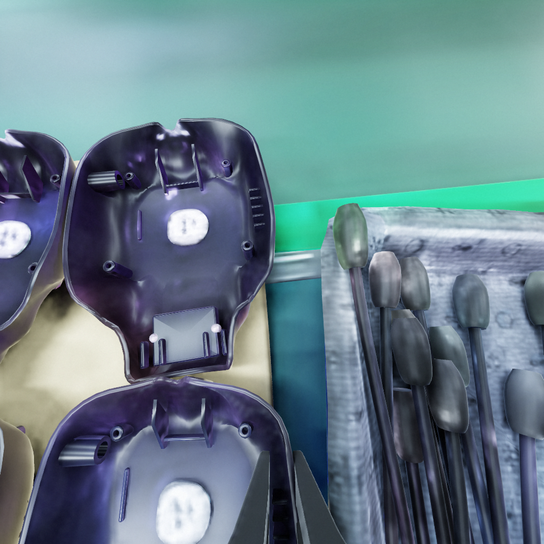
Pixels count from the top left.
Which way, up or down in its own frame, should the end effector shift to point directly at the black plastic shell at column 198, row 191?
up
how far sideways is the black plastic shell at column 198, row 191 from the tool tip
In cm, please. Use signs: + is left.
+4.5
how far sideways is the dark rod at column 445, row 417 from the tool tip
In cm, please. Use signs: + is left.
-6.6
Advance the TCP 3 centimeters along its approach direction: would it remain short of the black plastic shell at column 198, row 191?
Yes.
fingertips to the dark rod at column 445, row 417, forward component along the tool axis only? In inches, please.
0.3
